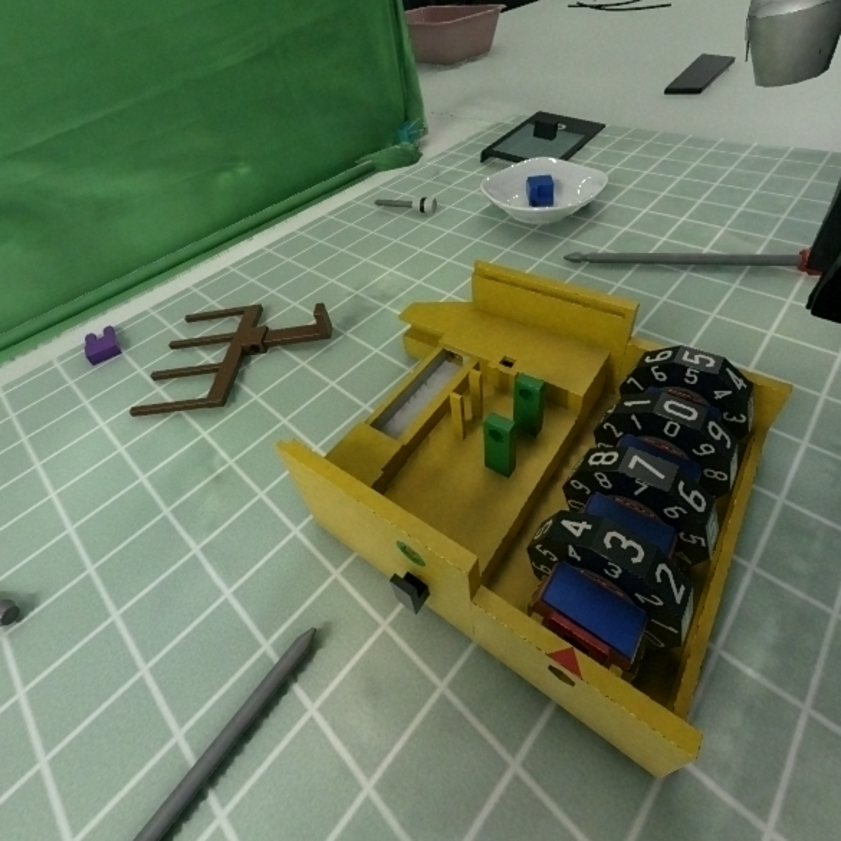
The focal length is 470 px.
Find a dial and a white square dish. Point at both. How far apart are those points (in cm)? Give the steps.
Dial: pixel (657, 426), depth ≈ 22.8 cm
White square dish: pixel (505, 186), depth ≈ 55.4 cm
Offset across the image ≈ 24.0 cm
Depth offset = 55.4 − 22.8 = 32.6 cm
Total distance = √(offset across the image² + depth offset²) = √(24.0² + 32.6²) = 40.5 cm
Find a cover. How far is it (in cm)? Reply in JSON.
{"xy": [545, 134], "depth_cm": 66.7}
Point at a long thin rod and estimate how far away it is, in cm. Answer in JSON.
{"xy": [153, 831], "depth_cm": 18.1}
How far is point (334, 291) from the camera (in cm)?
46.7
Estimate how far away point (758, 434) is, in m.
0.266
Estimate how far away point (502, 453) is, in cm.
24.7
